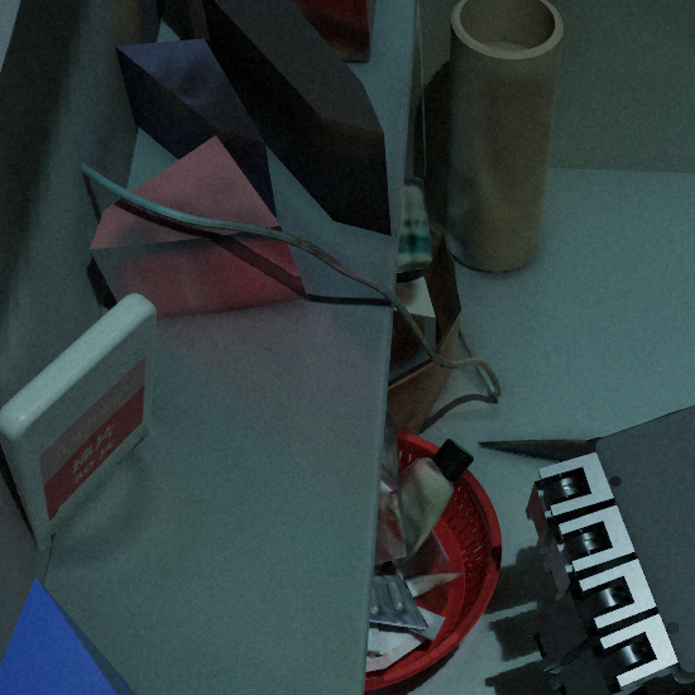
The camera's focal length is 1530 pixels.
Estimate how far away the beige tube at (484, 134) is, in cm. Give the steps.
Actual span ≈ 6.7 cm
Endpoints: (447, 133), (551, 136)
Apparent span = √((551 - 447)² + (136 - 133)²) = 104 px
Depth = focal length · actual span / apparent span = 1530 · 6.7 / 104 = 98.6 cm
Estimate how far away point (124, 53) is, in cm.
79.2
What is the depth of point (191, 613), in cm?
68.4
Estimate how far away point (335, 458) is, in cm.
73.2
